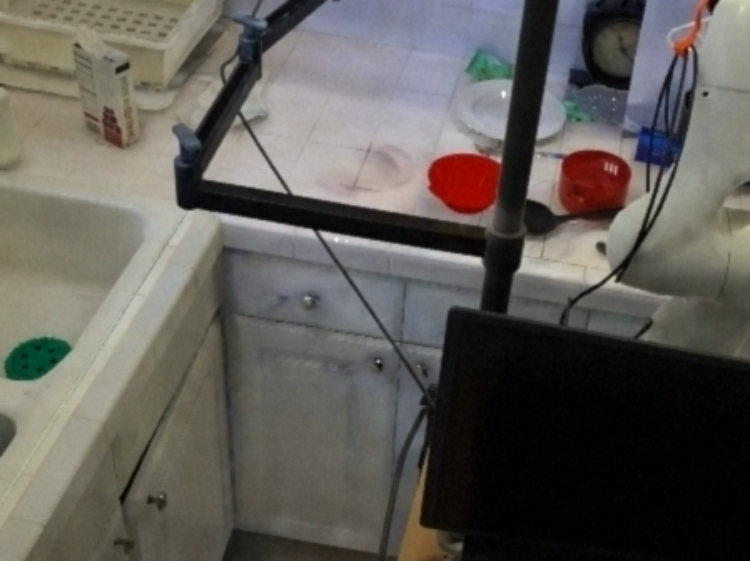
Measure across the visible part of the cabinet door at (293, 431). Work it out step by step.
Actual size ≈ 30.8 cm
Edge pixels: (232, 427), (393, 439)
Size in pixels = √((393 - 232)² + (439 - 427)²) = 161 px
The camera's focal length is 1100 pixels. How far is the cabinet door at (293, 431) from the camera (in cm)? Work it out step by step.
Depth = focal length · actual size / size in pixels = 1100 · 30.8 / 161 = 210.4 cm
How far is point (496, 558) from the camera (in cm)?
107.7
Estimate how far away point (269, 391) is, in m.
2.00
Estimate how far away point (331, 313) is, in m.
1.86
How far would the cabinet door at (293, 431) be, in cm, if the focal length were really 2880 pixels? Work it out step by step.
Depth = focal length · actual size / size in pixels = 2880 · 30.8 / 161 = 551.0 cm
